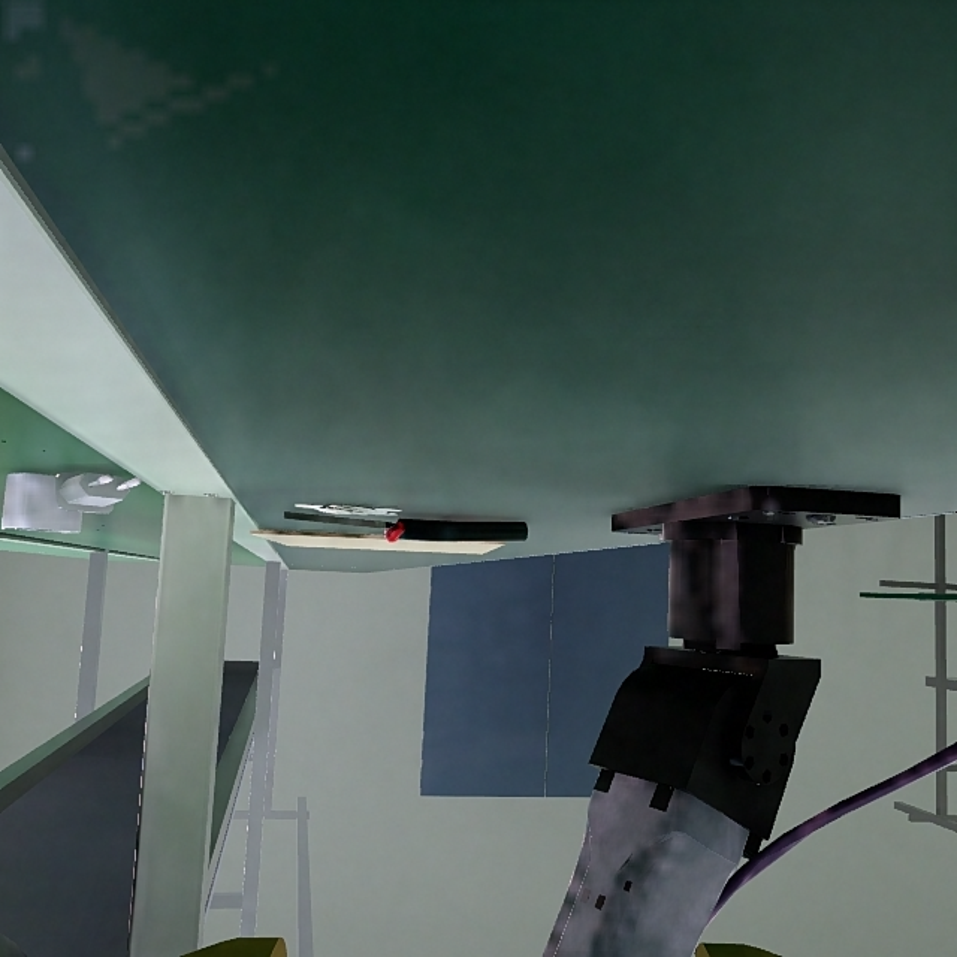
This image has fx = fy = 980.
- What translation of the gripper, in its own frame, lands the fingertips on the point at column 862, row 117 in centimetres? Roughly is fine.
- right: 4 cm, up: 7 cm, forward: 3 cm
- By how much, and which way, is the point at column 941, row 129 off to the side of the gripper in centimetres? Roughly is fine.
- right: 5 cm
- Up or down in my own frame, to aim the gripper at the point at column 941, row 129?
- up
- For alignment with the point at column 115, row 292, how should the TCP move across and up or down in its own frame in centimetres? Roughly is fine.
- left: 7 cm, up: 5 cm
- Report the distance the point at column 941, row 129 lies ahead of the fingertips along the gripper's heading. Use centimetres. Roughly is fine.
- 4 cm
